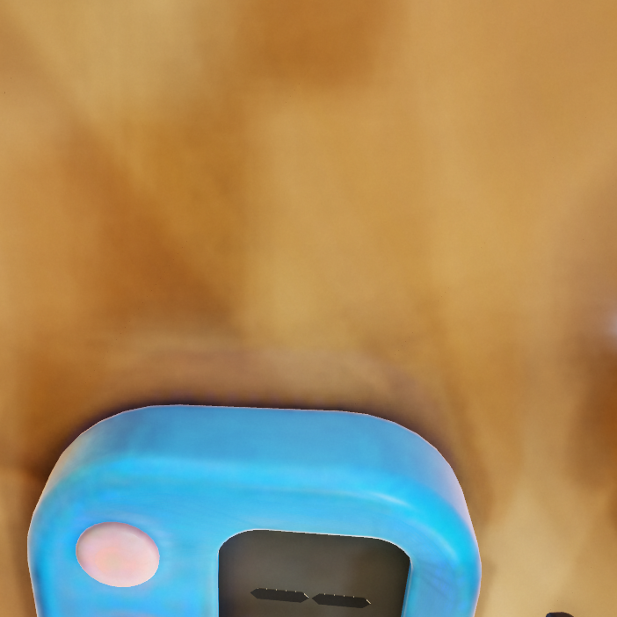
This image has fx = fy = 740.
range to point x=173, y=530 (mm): 92
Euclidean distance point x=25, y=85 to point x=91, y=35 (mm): 10
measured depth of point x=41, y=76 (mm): 81
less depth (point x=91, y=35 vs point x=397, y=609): point x=91, y=35
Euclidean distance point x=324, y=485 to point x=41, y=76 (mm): 57
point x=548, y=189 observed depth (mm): 88
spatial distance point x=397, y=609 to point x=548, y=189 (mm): 59
